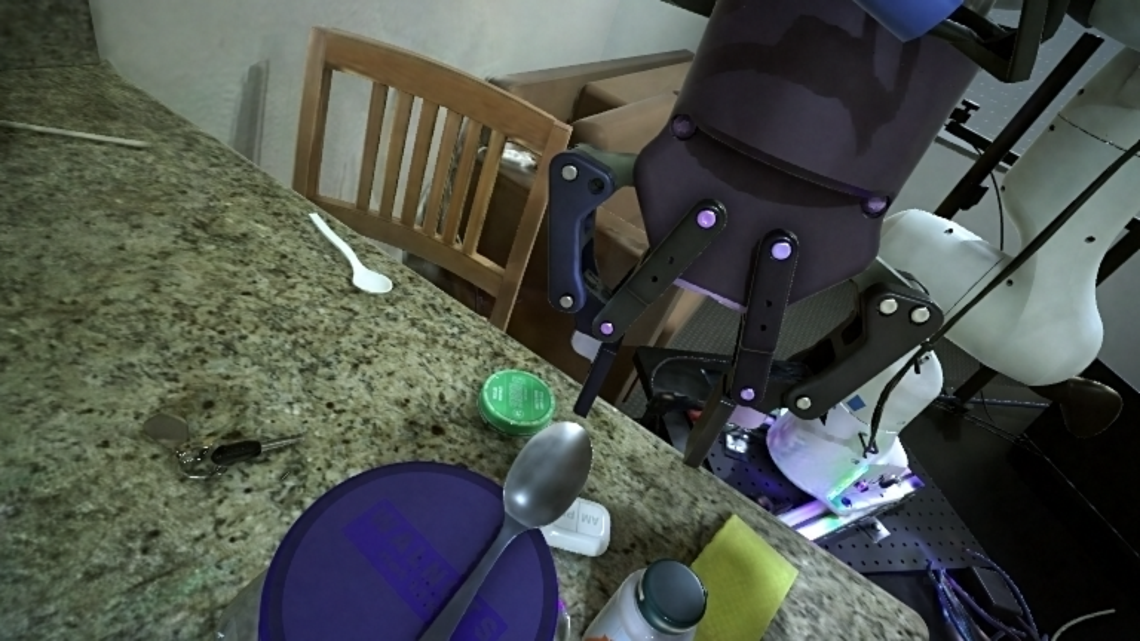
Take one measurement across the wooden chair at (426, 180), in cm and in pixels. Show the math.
True size ≈ 47.5 cm
Opposite edges: (295, 137), (541, 219)
Apparent size = √((541 - 295)² + (219 - 137)²) = 259 px
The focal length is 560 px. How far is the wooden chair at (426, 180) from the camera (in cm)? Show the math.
Depth = focal length · true size / apparent size = 560 · 47.5 / 259 = 102.7 cm
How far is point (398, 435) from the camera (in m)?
0.473
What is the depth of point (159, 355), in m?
0.460
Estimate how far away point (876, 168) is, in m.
0.150
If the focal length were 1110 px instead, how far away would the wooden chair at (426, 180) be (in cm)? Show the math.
Depth = focal length · true size / apparent size = 1110 · 47.5 / 259 = 203.6 cm
